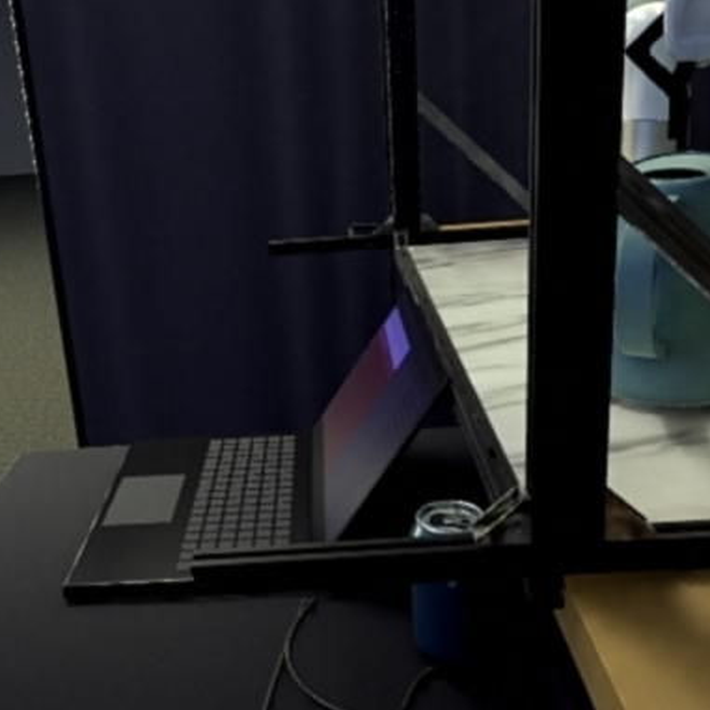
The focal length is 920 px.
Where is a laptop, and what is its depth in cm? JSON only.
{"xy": [155, 500], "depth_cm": 105.5}
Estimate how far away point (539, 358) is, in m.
0.480
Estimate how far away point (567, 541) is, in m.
0.510
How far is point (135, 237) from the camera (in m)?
2.111
